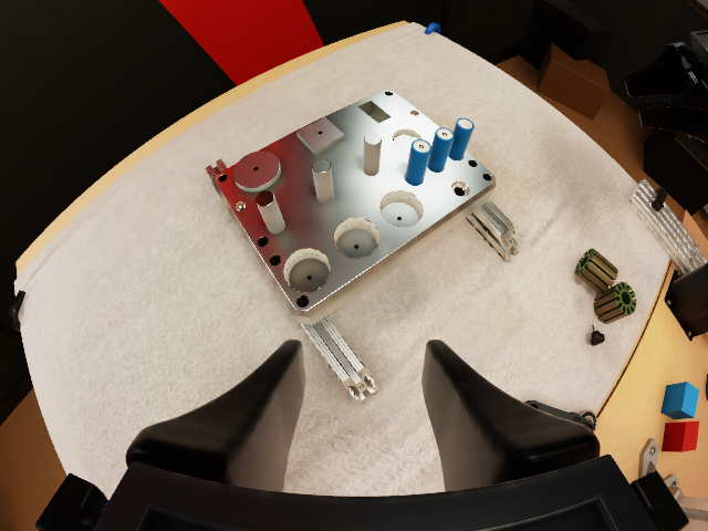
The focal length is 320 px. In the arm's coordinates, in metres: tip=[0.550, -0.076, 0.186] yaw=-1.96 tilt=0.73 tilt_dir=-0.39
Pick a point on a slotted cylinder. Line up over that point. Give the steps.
Slotted cylinder: pixel (606, 304)
Going straight down, the gripper lands at: (359, 380)
Gap right in the picture ≈ 0.285 m
Gap up in the picture ≈ 0.063 m
Picture right, in the arm's axes = (cos(yaw), sin(yaw)) = (cos(-1.96), sin(-1.96)) = (-0.379, -0.925)
Picture up, in the arm's axes = (-sin(yaw), cos(yaw)) = (0.925, -0.379)
Move = gap right · picture right + gap up · picture up = 0.285 · (-0.379, -0.925) + 0.063 · (0.925, -0.379) = (-0.050, -0.288) m
Goal = tip + move = (0.550, -0.076) + (-0.050, -0.288) = (0.500, -0.364) m
Distance to move = √((-0.050)² + (-0.288)²) = 0.292 m
Lined up already (within 0.02 m)? 0.292 ≥ 0.02, so no
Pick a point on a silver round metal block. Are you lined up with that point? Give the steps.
Silver round metal block: pixel (258, 164)
Going straight down, the gripper lands at: (359, 380)
Gap right in the picture ≈ -0.105 m
Gap up in the picture ≈ 0.202 m
Picture right, in the arm's axes = (cos(yaw), sin(yaw)) = (cos(-1.96), sin(-1.96)) = (-0.379, -0.925)
Picture up, in the arm's axes = (-sin(yaw), cos(yaw)) = (0.925, -0.379)
Move = gap right · picture right + gap up · picture up = -0.105 · (-0.379, -0.925) + 0.202 · (0.925, -0.379) = (0.227, 0.021) m
Goal = tip + move = (0.550, -0.076) + (0.227, 0.021) = (0.777, -0.055) m
Distance to move = √(0.227² + 0.021²) = 0.228 m
Lined up (within 0.02 m)? 0.228 ≥ 0.02, so no
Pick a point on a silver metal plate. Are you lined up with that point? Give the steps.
Silver metal plate: pixel (362, 185)
Going straight down, the gripper lands at: (359, 380)
Gap right in the picture ≈ 0.001 m
Gap up in the picture ≈ 0.177 m
Picture right, in the arm's axes = (cos(yaw), sin(yaw)) = (cos(-1.96), sin(-1.96)) = (-0.379, -0.925)
Picture up, in the arm's axes = (-sin(yaw), cos(yaw)) = (0.925, -0.379)
Move = gap right · picture right + gap up · picture up = 0.001 · (-0.379, -0.925) + 0.177 · (0.925, -0.379) = (0.163, -0.068) m
Goal = tip + move = (0.550, -0.076) + (0.163, -0.068) = (0.713, -0.144) m
Distance to move = √(0.163² + (-0.068)²) = 0.177 m
Lined up (within 0.02 m)? 0.177 ≥ 0.02, so no
